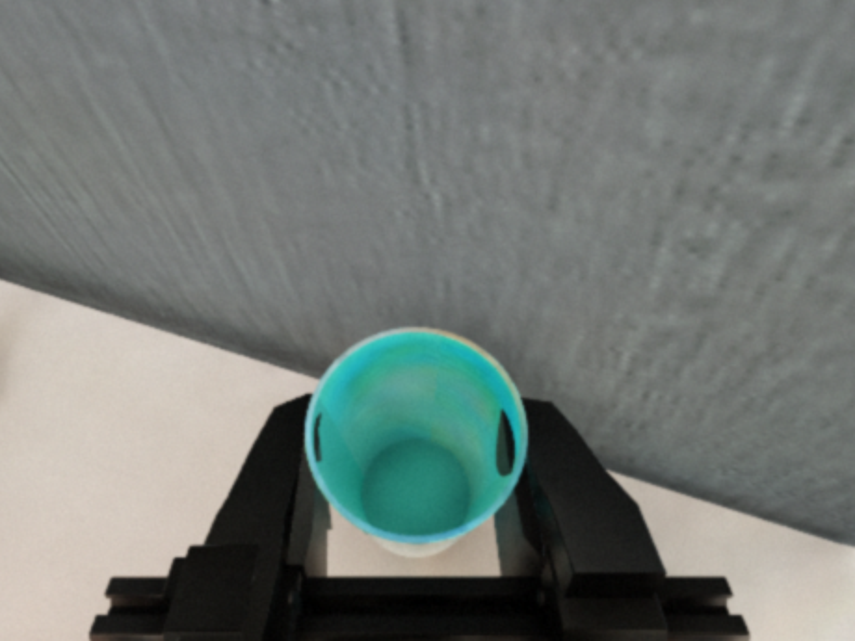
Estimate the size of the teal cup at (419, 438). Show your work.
Physical size ≈ 4.0 cm
Opposite edges: (338, 357), (494, 513)
Size in pixels = √((494 − 338)² + (513 − 357)²) = 221 px
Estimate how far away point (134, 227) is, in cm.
16.3
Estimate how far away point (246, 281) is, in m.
0.167
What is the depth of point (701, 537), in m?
0.176
